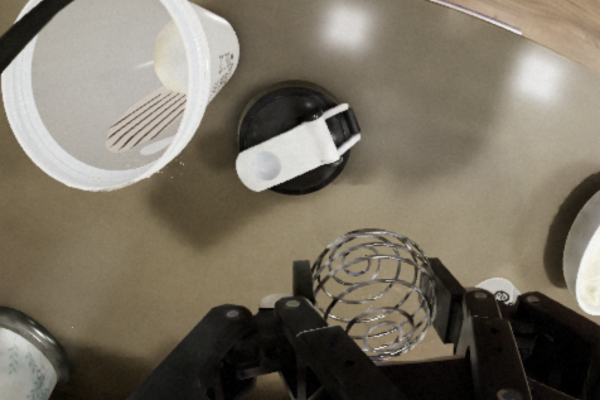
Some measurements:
**gripper pushed 30 cm where it points... still short of the bottle lid near (282, 152)?**
No

**The bottle lid near (282, 152) is to the right of the end effector, true?**
No

**What's the along-axis gap between the gripper tips and the white bowl near (574, 242) in centimeters?**
14.6 cm

**How far apart sideways are the gripper tips and the white bowl near (574, 242), and in what direction in centimeters?**
Right 24.9 cm

